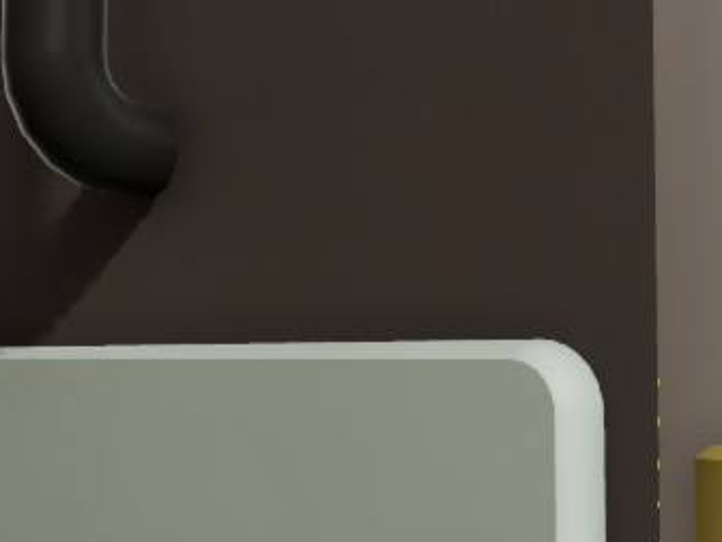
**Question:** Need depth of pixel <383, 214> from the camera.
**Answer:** About 0.178 meters from the camera.

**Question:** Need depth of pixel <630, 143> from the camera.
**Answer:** About 0.149 meters from the camera.

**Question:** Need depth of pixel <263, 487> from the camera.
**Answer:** About 0.185 meters from the camera.

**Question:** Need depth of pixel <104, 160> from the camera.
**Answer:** About 0.209 meters from the camera.

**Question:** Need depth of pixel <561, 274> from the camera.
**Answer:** About 0.155 meters from the camera.

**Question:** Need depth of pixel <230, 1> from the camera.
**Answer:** About 0.208 meters from the camera.

